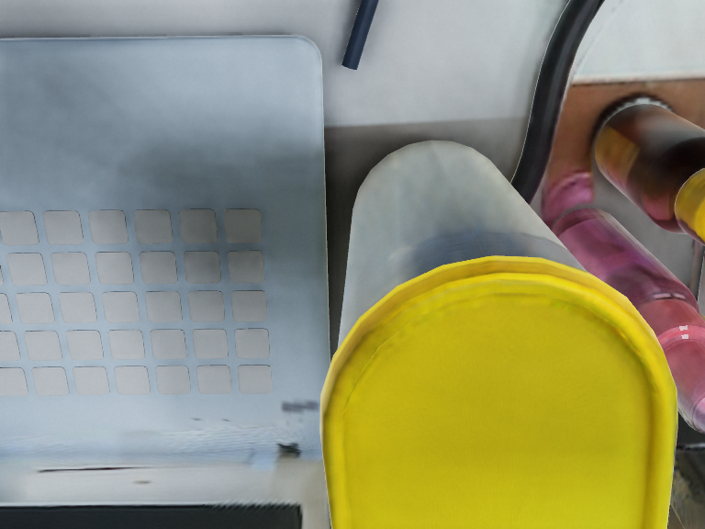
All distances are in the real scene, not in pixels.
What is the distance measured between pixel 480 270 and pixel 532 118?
148 mm

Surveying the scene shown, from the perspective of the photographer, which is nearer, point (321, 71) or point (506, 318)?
point (506, 318)

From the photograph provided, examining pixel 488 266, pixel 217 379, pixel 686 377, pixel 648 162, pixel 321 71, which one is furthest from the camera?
pixel 217 379

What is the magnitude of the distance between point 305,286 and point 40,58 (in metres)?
0.14

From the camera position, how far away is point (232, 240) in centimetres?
30.8

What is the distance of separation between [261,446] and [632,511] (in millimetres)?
203

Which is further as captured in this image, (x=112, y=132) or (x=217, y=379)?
(x=217, y=379)

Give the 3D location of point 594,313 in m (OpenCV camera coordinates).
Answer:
(0.055, 0.011, 0.165)

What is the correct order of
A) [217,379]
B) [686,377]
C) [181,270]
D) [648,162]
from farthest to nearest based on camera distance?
1. [217,379]
2. [181,270]
3. [648,162]
4. [686,377]

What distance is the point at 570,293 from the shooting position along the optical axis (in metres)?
0.16

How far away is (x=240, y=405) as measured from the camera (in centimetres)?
34.3

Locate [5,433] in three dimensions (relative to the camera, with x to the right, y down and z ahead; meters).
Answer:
(-0.167, 0.082, 0.349)

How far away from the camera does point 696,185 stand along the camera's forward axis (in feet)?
0.76

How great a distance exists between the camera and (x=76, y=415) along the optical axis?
0.34 meters

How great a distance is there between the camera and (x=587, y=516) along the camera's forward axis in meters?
0.19

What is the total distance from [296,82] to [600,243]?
5.27 inches

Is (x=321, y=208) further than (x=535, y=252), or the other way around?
(x=321, y=208)

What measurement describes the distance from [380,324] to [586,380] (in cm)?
5.2

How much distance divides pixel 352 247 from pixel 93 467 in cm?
18.4

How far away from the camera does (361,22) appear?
0.28m

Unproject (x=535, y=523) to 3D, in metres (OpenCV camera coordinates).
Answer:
(0.048, 0.068, 0.190)

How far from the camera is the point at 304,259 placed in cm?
31.3

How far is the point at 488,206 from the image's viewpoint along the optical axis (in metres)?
0.21
